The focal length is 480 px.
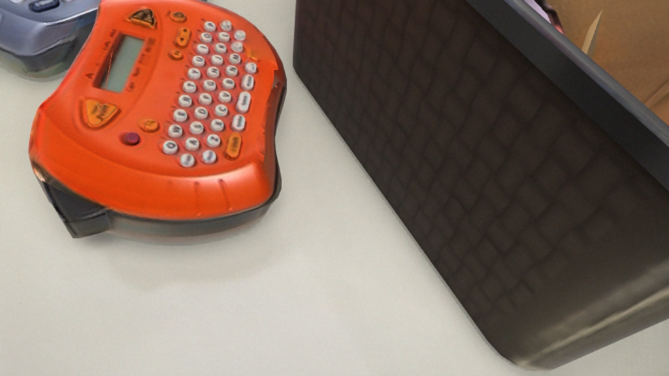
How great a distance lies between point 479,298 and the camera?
244 mm

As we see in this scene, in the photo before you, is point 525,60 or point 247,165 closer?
point 525,60

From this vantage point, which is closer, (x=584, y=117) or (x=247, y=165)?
(x=584, y=117)

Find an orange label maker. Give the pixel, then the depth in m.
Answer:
[190, 130], 0.244 m

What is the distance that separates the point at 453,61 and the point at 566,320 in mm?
116

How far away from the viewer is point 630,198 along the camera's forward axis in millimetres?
151

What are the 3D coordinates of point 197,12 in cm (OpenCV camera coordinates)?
(-8.3, -10.7, 29.4)

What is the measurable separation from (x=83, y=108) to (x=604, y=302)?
23.9cm

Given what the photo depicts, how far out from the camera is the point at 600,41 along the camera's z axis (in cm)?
19.5

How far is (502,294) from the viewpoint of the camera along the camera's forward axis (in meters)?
0.23

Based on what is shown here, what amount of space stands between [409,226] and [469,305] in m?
0.05

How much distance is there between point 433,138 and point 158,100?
0.14 metres

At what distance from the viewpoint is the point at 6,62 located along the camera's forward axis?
295 mm

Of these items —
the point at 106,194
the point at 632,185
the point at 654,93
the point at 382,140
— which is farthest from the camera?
the point at 382,140

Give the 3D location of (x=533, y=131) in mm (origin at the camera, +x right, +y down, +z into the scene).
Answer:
(72, -21, 176)

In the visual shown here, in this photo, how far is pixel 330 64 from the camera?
0.29 metres

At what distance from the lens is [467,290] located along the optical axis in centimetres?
25.1

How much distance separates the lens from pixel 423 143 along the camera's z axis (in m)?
0.24
